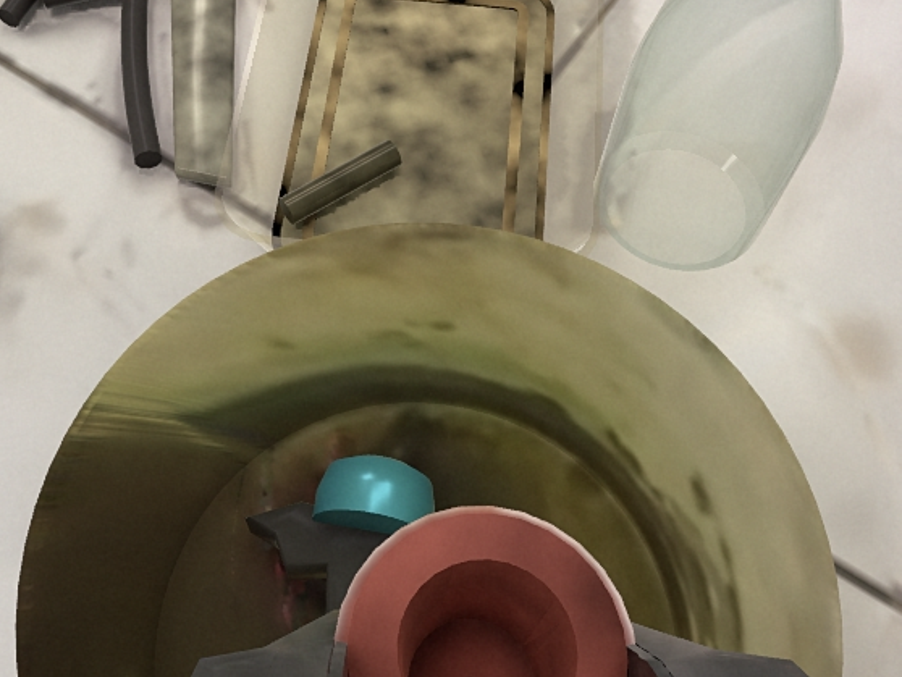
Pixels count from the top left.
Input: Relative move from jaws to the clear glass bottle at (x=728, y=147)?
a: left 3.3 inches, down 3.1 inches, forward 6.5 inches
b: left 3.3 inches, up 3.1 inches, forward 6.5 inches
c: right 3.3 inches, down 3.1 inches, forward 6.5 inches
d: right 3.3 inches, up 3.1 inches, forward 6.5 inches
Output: d
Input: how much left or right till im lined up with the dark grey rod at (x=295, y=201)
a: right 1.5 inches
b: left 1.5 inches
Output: b
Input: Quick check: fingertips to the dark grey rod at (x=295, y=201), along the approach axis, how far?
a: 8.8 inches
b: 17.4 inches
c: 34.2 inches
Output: a
